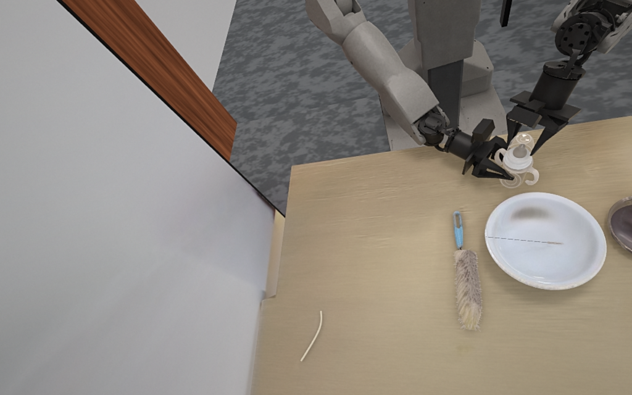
The photo places the clear cap at (523, 144) at a depth of 627 millimetres.
The distance from the camera to the surface at (556, 83) is 548 millimetres.
Checking the surface at (433, 113) against the clear handled container at (523, 172), the one with less depth is the clear handled container at (523, 172).
Of the bottle brush at (465, 309) and the surface at (379, 55), the one farther from the camera is the surface at (379, 55).
The actual distance between the surface at (484, 97) and the white round dish at (562, 263) is close to 1015 millimetres.
